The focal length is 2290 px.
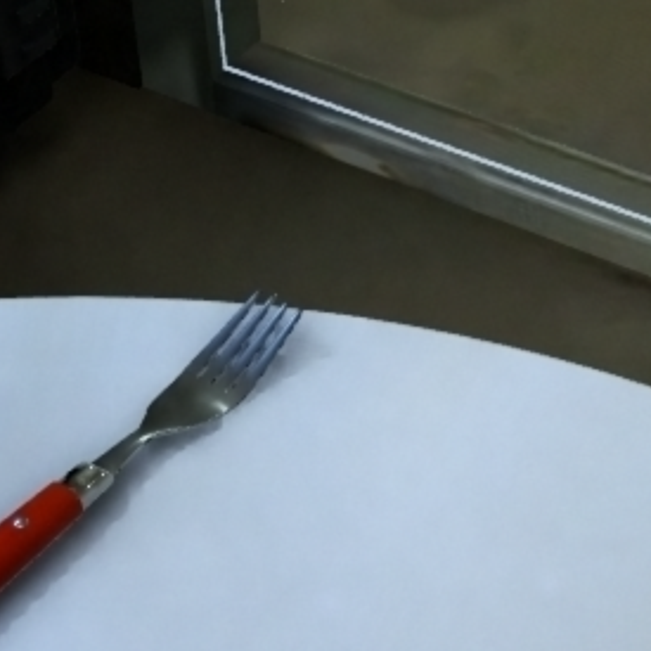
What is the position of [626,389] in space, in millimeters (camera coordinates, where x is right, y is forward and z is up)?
(101, 768, -22)

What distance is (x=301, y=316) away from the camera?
0.807m

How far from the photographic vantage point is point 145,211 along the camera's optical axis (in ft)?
6.727

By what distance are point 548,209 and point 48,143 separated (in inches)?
19.17

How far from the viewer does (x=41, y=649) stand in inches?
27.59

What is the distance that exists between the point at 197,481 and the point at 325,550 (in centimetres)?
5.3

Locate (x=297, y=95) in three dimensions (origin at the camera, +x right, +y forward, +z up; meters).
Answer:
(-0.026, 2.100, 0.211)

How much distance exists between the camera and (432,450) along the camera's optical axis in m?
0.752

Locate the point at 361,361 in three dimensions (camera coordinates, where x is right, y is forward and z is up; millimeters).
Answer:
(12, 787, -12)

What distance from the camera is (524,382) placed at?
0.774m

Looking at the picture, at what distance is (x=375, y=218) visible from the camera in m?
2.022

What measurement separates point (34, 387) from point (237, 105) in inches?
53.47

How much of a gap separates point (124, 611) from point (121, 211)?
1362mm

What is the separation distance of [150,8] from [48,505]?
1437 mm

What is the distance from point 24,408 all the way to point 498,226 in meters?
1.253

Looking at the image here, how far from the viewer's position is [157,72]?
7.114 feet

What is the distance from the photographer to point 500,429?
2.485 feet

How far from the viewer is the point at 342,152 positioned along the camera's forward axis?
81.89 inches
